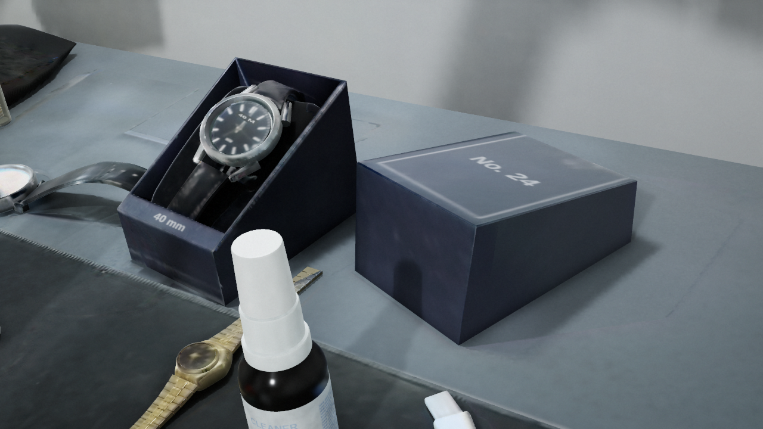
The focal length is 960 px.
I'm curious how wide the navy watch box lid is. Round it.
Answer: Best guess: 0.14 metres.
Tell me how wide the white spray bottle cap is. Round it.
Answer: About 0.02 metres, judging by the image.
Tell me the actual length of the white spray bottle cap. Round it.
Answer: Approximately 0.03 metres.
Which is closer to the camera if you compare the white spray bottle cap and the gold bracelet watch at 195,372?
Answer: The white spray bottle cap, I think.
